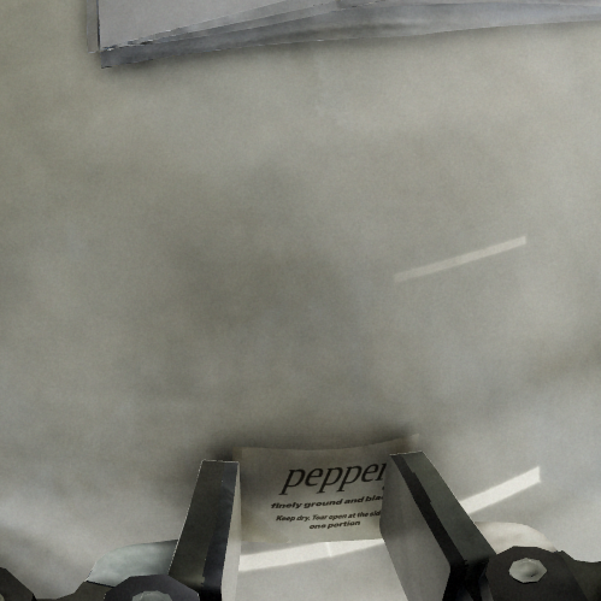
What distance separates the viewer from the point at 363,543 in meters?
0.093

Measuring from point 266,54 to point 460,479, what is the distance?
0.360 ft

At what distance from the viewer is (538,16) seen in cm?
8.7

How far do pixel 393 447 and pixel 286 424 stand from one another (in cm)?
2.3

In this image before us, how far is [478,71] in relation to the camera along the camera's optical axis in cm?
8.9

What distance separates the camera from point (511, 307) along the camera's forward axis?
9.2 centimetres

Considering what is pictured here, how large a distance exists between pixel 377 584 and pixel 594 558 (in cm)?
7.3

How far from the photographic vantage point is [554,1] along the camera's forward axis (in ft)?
0.278

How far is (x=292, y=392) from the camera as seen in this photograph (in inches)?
3.54

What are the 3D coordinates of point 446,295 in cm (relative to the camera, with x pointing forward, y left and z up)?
(9.1, -3.2, 0.0)

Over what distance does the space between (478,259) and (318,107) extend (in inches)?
1.95

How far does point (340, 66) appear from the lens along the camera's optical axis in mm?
87

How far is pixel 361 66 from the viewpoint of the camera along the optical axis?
87mm

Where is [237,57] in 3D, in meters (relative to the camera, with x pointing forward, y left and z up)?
(0.085, 0.014, 0.054)
